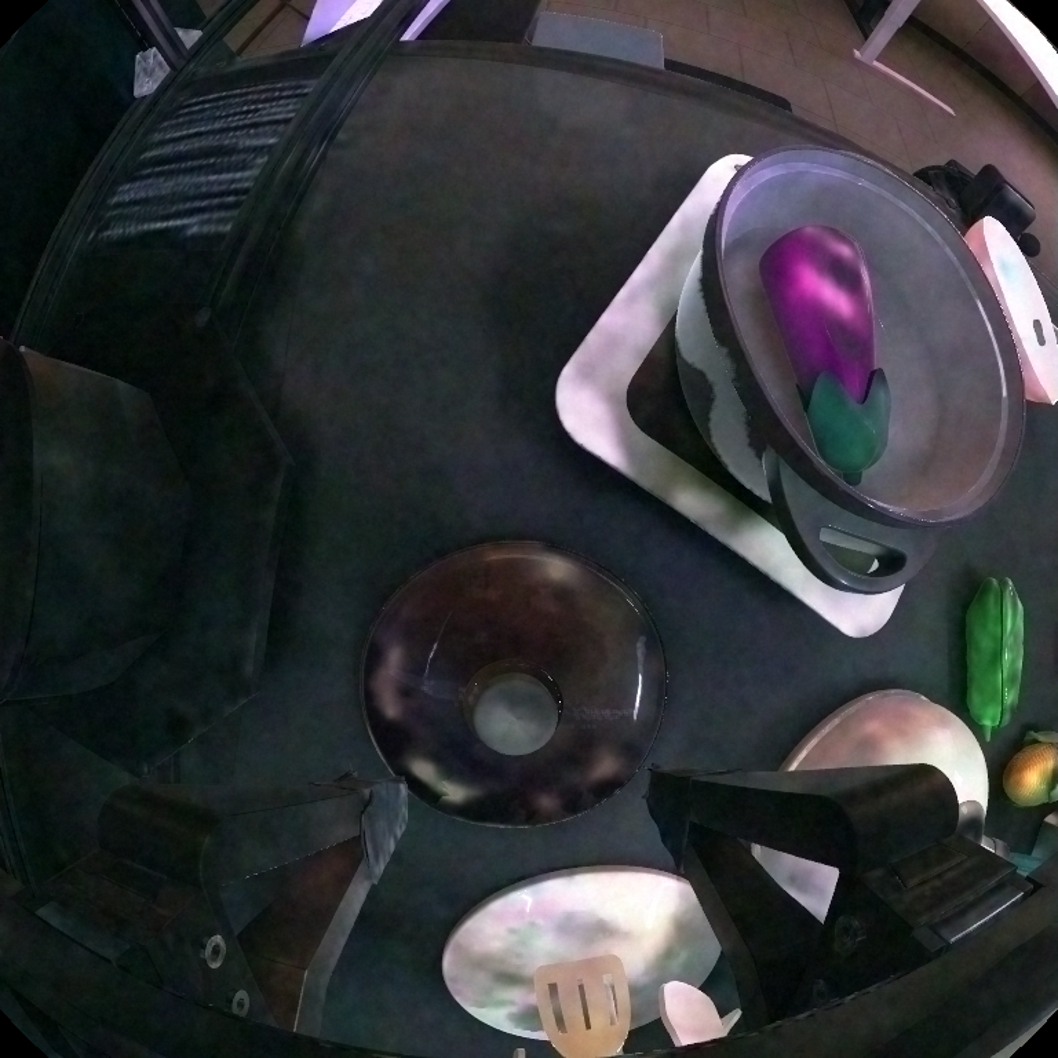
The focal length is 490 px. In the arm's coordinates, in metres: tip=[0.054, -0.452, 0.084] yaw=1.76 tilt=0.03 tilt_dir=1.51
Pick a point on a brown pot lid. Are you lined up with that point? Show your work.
Brown pot lid: at (511, 645)
Going straight down, the gripper lands at: (523, 735)
Gap right in the picture ≈ -0.003 m
Gap up in the picture ≈ 0.028 m
Picture right, in the arm's axes = (cos(yaw), sin(yaw)) = (cos(1.76), sin(1.76)) = (-0.188, 0.982)
Picture up, in the arm's axes = (-sin(yaw), cos(yaw)) = (-0.982, -0.188)
Move = gap right * picture right + gap up * picture up = -0.003 * (-0.188, 0.982) + 0.028 * (-0.982, -0.188) = (-0.027, -0.008) m
Goal = tip + move = (0.054, -0.452) + (-0.027, -0.008) = (0.027, -0.460) m
Distance to move = sqrt((-0.027)^2 + (-0.008)^2) = 0.028 m
Lined up (within 0.02 m)? 0.028 >= 0.02, so no
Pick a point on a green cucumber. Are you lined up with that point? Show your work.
Green cucumber: at (984, 621)
Going straight down, the gripper lands at: (523, 735)
Gap right in the picture ≈ 0.226 m
Gap up in the picture ≈ 0.021 m
Picture right, in the arm's axes = (cos(yaw), sin(yaw)) = (cos(1.76), sin(1.76)) = (-0.188, 0.982)
Picture up, in the arm's axes = (-sin(yaw), cos(yaw)) = (-0.982, -0.188)
Move = gap right * picture right + gap up * picture up = 0.226 * (-0.188, 0.982) + 0.021 * (-0.982, -0.188) = (-0.063, 0.218) m
Goal = tip + move = (0.054, -0.452) + (-0.063, 0.218) = (-0.009, -0.234) m
Distance to move = sqrt((-0.063)^2 + 0.218^2) = 0.227 m
Lined up (within 0.02 m)? 0.227 >= 0.02, so no
